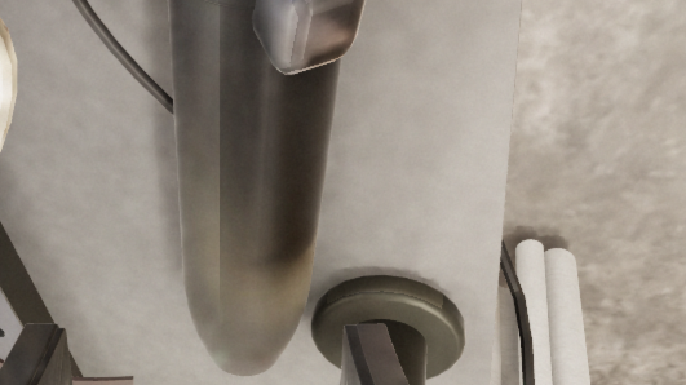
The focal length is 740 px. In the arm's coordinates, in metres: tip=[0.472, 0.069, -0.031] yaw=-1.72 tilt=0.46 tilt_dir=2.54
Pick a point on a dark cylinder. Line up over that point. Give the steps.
Dark cylinder: at (273, 39)
Where the gripper would land: (264, 188)
Offset right in the picture ≈ 0.003 m
Offset up in the picture ≈ 0.046 m
Picture right, in the arm's axes = (cos(yaw), sin(yaw)) = (cos(-1.72), sin(-1.72)) = (-0.149, -0.989)
Picture up, in the arm's axes = (-sin(yaw), cos(yaw)) = (0.989, -0.149)
Move = offset right * picture right + offset up * picture up = 0.003 * (-0.149, -0.989) + 0.046 * (0.989, -0.149) = (0.045, -0.010) m
New position = tip + move = (0.472, 0.069) + (0.045, -0.010) = (0.517, 0.059) m
Distance to move = sqrt(0.045^2 + (-0.010)^2) = 0.046 m
Lined up before moving (within 0.02 m)? 0.046 >= 0.02, so no
